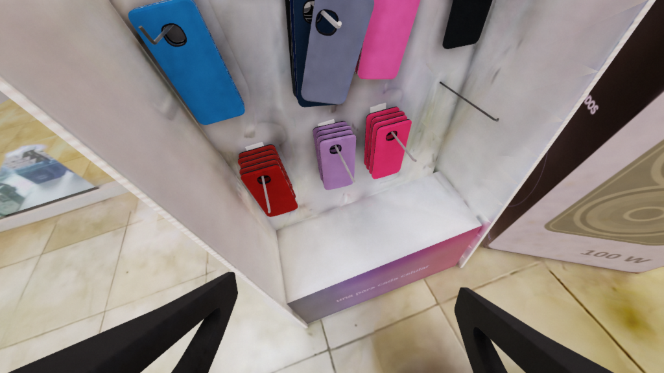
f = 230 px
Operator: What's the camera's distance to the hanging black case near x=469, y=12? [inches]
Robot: 15.3
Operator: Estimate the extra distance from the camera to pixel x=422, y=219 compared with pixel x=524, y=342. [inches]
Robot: 23.1
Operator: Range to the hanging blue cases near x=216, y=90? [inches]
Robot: 13.5
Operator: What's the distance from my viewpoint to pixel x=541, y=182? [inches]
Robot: 22.6
